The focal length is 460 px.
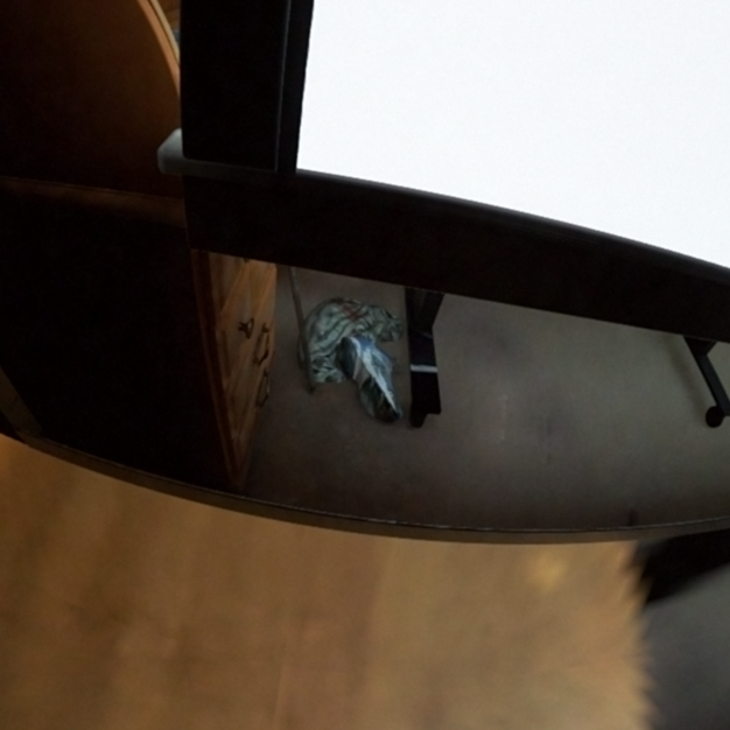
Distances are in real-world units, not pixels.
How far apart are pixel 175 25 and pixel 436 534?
1377 mm

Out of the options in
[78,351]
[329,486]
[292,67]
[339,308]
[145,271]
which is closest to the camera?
[292,67]

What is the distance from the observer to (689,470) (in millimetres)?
1166

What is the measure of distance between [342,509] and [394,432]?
0.800ft

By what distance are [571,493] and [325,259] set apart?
3.273 ft

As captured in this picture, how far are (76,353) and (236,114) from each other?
0.522 meters

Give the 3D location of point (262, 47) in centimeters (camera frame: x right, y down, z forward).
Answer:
(-7.0, -21.0, 25.1)

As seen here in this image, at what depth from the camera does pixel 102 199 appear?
40.1cm

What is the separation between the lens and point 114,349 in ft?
1.975

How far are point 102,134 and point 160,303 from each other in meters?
0.216

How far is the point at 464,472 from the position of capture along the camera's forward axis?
3.596 feet

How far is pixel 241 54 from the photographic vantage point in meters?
0.255

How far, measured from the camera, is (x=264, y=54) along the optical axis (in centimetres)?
25.5

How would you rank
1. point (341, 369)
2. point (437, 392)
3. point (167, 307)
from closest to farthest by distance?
point (167, 307), point (437, 392), point (341, 369)

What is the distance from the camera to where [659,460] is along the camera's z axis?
1.181 meters

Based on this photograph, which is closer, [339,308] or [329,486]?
[329,486]

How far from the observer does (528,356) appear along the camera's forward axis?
4.487 ft

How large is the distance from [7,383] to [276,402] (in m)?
0.650

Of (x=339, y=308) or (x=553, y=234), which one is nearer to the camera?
(x=553, y=234)

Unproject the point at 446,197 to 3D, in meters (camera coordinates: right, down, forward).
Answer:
(0.064, -0.128, 0.337)

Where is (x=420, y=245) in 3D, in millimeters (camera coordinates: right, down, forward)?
(47, -99, 373)

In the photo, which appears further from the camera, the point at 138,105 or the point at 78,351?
the point at 78,351

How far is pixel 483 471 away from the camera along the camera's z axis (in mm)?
1104
